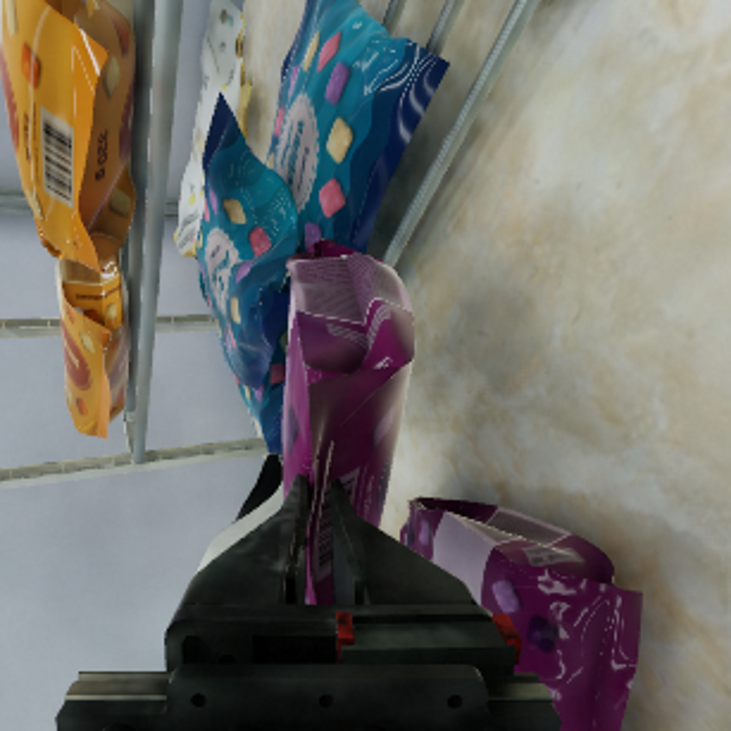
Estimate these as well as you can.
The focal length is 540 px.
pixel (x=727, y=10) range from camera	239 millimetres
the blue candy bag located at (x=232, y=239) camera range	441 millimetres
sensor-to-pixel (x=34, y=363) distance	737 millimetres
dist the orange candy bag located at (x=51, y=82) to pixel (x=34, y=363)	623 millimetres
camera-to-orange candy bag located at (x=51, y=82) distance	238 millimetres
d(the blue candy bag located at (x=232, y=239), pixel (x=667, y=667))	395 millimetres
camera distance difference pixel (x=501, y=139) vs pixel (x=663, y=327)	83 millimetres
